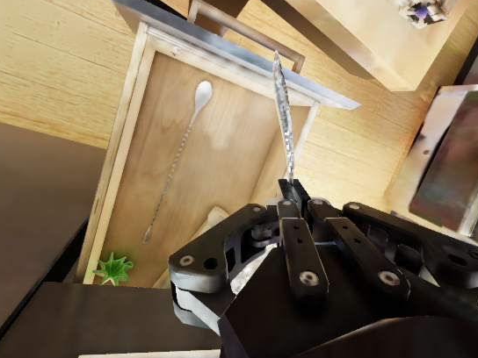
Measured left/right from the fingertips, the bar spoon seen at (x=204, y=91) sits 99mm to the left.
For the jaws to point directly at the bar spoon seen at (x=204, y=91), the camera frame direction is up.
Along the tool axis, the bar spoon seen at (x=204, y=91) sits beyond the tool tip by 226mm.
